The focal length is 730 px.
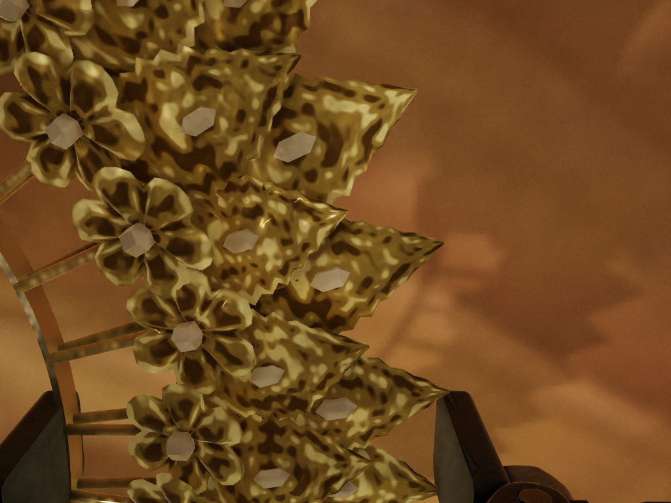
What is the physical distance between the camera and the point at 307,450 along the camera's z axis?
14.2 centimetres

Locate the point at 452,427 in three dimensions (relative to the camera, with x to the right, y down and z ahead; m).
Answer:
(0.022, 0.033, 0.137)

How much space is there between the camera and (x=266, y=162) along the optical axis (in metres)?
0.130

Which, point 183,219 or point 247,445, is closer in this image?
point 183,219

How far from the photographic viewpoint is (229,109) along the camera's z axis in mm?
124

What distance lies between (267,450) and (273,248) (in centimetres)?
4.1

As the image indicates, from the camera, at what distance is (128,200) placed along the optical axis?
0.120 meters

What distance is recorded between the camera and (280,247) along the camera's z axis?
0.134m

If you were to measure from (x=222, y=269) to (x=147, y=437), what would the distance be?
0.115ft

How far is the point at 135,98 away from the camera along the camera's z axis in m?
0.125

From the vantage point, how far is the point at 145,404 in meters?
0.135

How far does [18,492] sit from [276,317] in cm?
5.3

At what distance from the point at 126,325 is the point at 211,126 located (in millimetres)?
45

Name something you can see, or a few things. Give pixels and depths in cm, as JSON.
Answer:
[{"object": "ornate gold jewelry", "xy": [253, 314], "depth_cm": 13.8}]

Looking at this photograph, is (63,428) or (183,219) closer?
(183,219)

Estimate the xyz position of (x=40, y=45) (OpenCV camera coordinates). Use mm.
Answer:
(-48, -33, 118)

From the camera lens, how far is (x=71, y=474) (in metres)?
0.148
